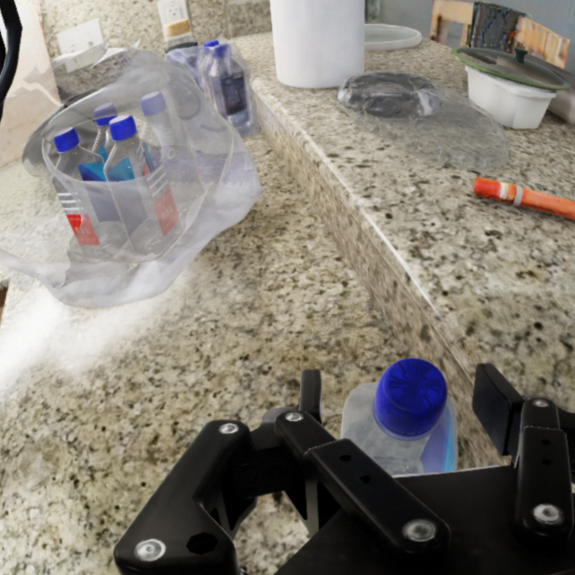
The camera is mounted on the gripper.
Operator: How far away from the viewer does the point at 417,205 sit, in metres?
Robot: 0.345
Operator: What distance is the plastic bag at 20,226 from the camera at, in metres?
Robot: 0.502
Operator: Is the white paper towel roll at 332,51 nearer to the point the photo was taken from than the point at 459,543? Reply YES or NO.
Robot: NO.
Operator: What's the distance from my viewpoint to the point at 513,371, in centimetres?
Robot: 22.1
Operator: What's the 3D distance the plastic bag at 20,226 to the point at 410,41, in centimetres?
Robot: 82.4
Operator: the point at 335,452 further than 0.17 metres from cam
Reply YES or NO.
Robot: NO.
